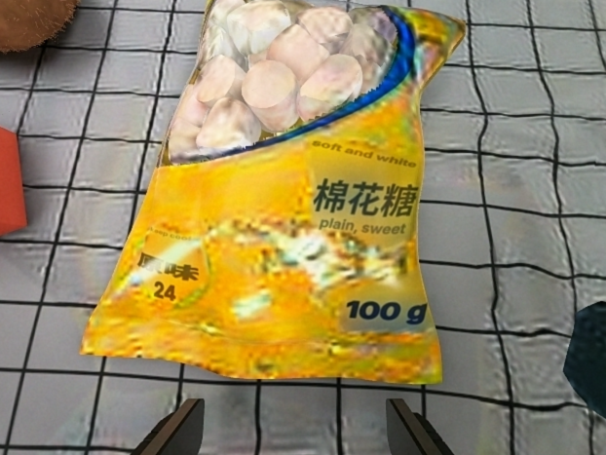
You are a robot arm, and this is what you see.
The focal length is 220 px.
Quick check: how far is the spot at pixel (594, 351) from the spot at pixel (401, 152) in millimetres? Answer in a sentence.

In the real scene, the spot at pixel (594, 351) and the spot at pixel (401, 152) are separated by 169 millimetres, point to point.

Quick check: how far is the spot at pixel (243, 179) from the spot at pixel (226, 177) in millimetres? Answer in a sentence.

In the real scene, the spot at pixel (243, 179) and the spot at pixel (226, 177) are separated by 8 millimetres, point to point.

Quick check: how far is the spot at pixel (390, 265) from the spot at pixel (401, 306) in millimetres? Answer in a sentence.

In the real scene, the spot at pixel (390, 265) and the spot at pixel (401, 306) are separated by 21 millimetres, point to point.

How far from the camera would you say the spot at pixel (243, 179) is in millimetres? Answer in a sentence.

The photo places the spot at pixel (243, 179) at a depth of 97 millimetres.

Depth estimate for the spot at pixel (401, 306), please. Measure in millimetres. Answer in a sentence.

The spot at pixel (401, 306) appears at a camera distance of 103 millimetres.

